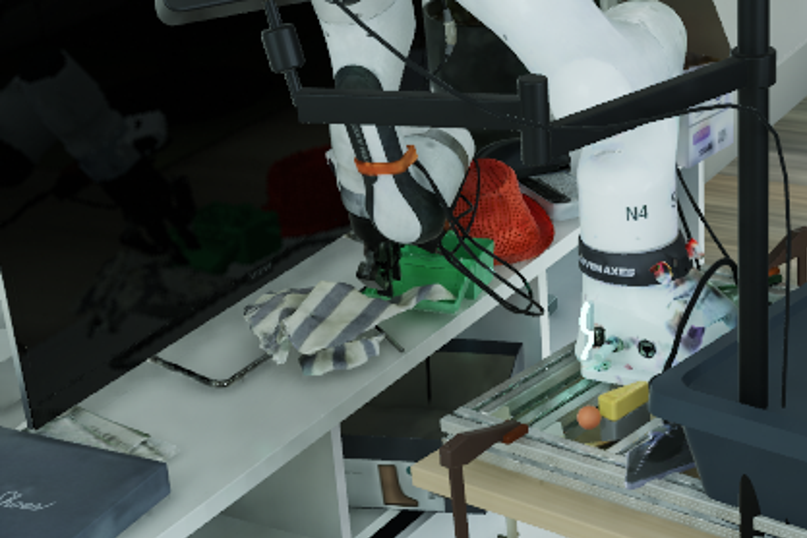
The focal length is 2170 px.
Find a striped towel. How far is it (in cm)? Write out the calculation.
Position in the image: (333, 306)
Endpoints: (345, 282), (360, 363)
Size in pixels = sqrt((360 - 345)^2 + (363 - 282)^2) = 82 px
True size ≈ 10.9 cm
Distance = focal length * true size / size in pixels = 2170 * 10.9 / 82 = 288.5 cm
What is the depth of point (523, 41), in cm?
230.8
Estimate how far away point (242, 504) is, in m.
2.904
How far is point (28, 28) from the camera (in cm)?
251.5
